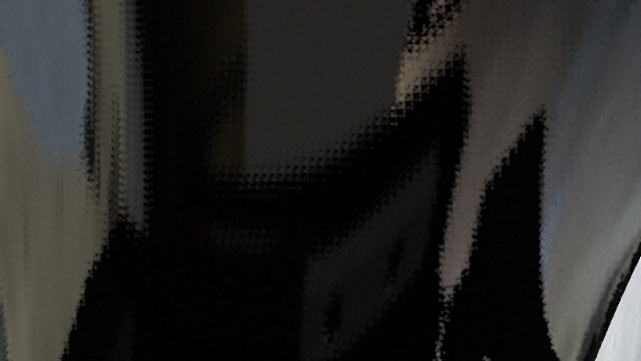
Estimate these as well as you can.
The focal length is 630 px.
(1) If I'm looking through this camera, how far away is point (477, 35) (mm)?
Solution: around 31 millimeters
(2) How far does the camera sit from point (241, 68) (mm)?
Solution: around 31 millimeters
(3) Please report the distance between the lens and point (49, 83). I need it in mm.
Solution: around 34 millimeters
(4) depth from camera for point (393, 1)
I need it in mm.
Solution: around 30 millimeters
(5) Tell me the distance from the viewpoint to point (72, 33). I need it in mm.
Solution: around 32 millimeters
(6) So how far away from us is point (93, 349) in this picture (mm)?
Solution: around 42 millimeters
